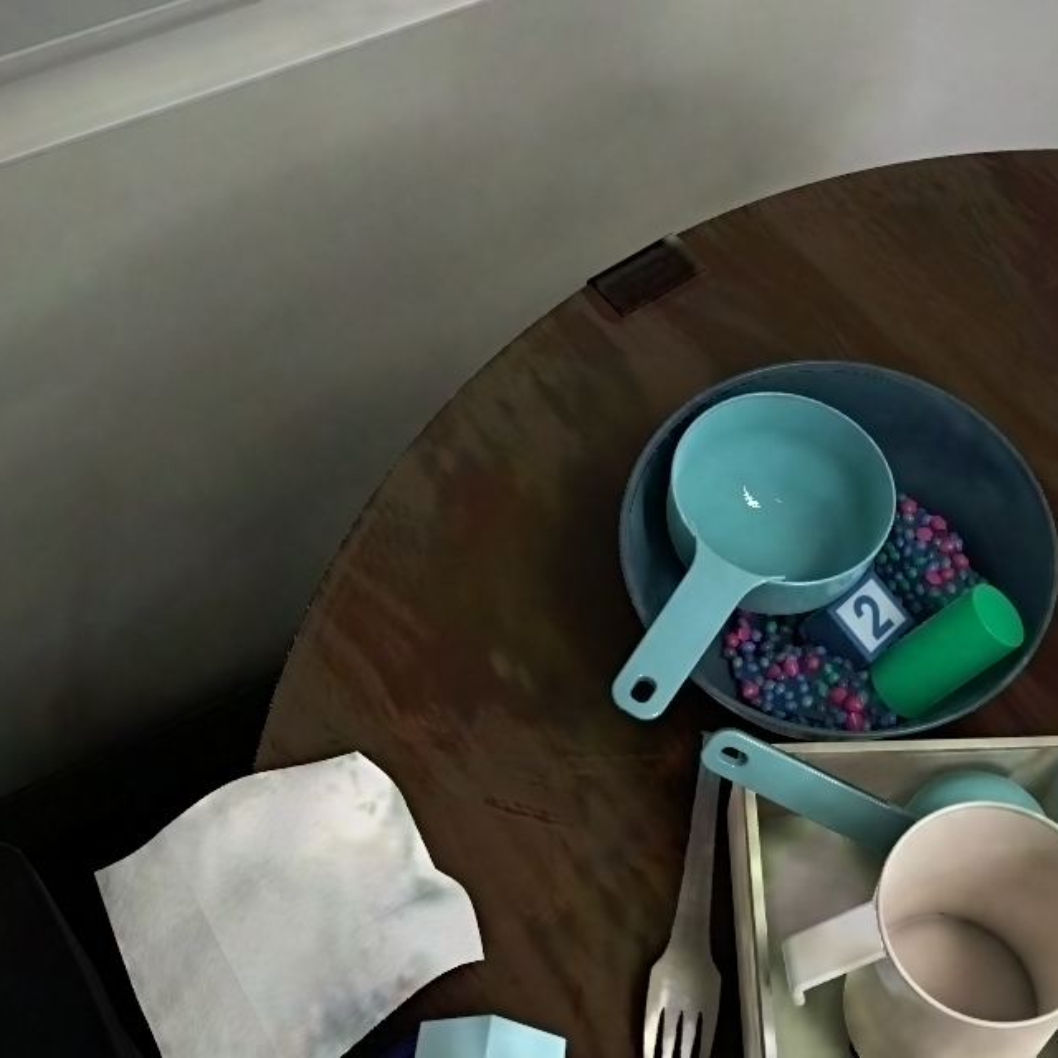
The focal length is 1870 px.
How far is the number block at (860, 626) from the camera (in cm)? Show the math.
Real span ≈ 2.8 cm
Endpoints: (837, 598), (882, 651)
Span in pixels = √((882 - 837)² + (651 - 598)²) = 70 px
Distance from the camera = focal length × real span / span in pixels = 1870 × 2.8 / 70 = 74.8 cm
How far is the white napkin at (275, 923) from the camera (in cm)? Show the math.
Real span ≈ 11.8 cm
Endpoints: (143, 1011), (418, 830)
Span in pixels = √((418 - 143)² + (1011 - 830)²) = 329 px
Distance from the camera = focal length × real span / span in pixels = 1870 × 11.8 / 329 = 67.1 cm
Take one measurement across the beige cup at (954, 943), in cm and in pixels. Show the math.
Real span ≈ 7.9 cm
Endpoints: (884, 865), (1044, 1043)
Span in pixels = √((1044 - 884)² + (1043 - 865)²) = 239 px
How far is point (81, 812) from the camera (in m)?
1.79
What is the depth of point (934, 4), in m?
1.53
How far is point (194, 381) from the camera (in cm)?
139.6
